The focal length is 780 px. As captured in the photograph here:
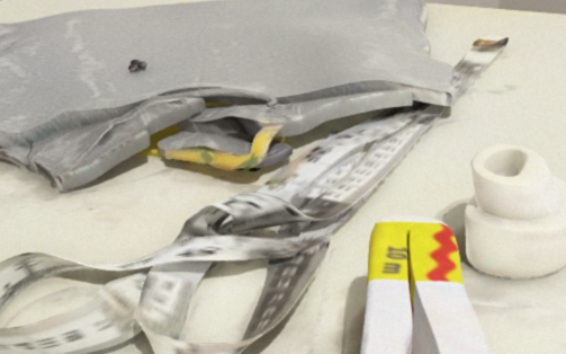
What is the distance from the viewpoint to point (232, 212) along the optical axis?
13.18 inches

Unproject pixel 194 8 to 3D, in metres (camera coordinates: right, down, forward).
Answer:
(-0.071, -0.134, 0.617)

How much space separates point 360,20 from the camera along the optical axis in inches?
22.45

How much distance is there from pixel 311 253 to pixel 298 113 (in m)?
0.106

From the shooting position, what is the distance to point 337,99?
0.429 meters

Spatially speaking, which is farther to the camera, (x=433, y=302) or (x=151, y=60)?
(x=151, y=60)

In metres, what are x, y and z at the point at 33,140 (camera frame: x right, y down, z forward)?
(-0.140, -0.021, 0.433)

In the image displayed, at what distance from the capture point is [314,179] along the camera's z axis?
1.287ft

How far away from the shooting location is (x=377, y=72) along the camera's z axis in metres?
0.457

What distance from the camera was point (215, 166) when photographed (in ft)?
1.310

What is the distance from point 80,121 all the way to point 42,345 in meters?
0.179

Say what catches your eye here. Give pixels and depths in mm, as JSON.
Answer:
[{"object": "measuring tape", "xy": [127, 311], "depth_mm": 298}, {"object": "small white tape roll", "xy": [521, 221], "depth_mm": 313}, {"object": "folded grey cloth", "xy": [273, 53], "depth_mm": 517}]

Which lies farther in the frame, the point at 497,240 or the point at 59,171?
the point at 59,171

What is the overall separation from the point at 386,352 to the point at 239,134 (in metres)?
0.214

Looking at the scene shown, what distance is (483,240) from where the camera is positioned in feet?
1.045

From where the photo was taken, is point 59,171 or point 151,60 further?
point 151,60

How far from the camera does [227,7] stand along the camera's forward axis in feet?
2.007

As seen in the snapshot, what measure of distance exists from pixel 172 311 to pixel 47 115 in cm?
18.9
